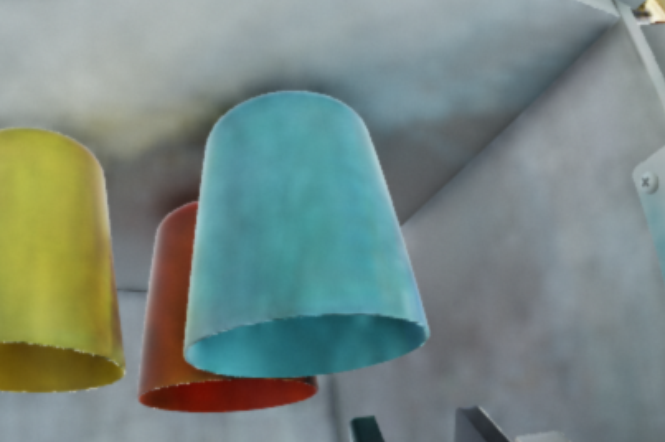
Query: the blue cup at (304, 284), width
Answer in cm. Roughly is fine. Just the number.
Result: 6
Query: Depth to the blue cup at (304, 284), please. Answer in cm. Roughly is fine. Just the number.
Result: 17
